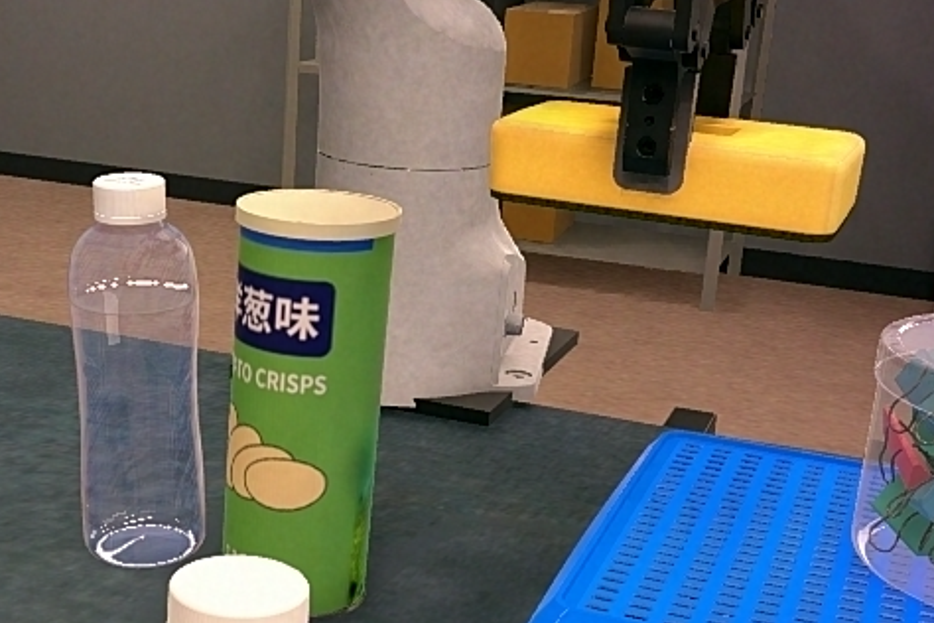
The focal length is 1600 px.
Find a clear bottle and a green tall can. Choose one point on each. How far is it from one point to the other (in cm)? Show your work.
Clear bottle: at (136, 280), depth: about 67.9 cm
Green tall can: at (332, 296), depth: about 64.1 cm
Gap in the image plane: about 8.3 cm
Depth gap = 67.9 - 64.1 = 3.8 cm
Total distance = sqrt(gap in the image plane^2 + depth gap^2) = sqrt(8.3^2 + 3.8^2) = 9.1 cm
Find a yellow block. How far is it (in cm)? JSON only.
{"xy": [726, 164], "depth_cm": 48.8}
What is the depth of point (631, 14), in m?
0.462
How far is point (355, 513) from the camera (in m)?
0.684
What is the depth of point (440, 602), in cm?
71.4
